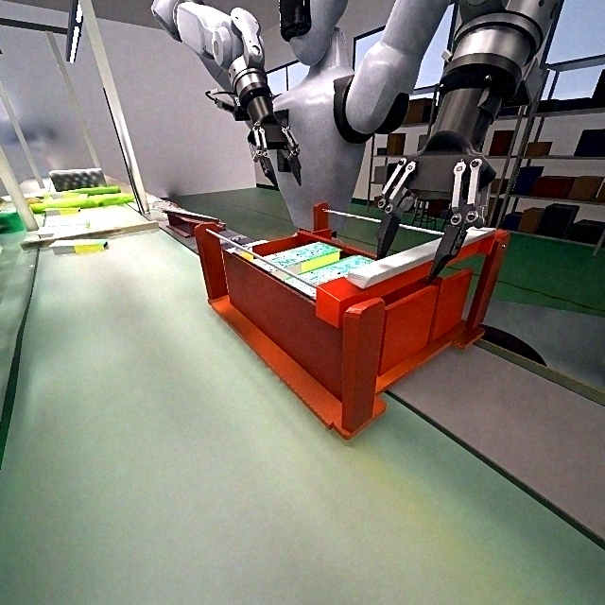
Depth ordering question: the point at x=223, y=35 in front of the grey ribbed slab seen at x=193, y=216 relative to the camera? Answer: Yes
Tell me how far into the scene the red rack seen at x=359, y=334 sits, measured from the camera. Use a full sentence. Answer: Along the camera's viewing axis, the red rack seen at x=359, y=334 is 25.3cm out.
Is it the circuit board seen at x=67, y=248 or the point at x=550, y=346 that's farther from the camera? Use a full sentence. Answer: Between the point at x=550, y=346 and the circuit board seen at x=67, y=248, the one that lies farther from the camera is the circuit board seen at x=67, y=248.
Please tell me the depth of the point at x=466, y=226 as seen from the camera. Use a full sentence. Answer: Seen from the camera, the point at x=466, y=226 lies at a depth of 27.0cm.
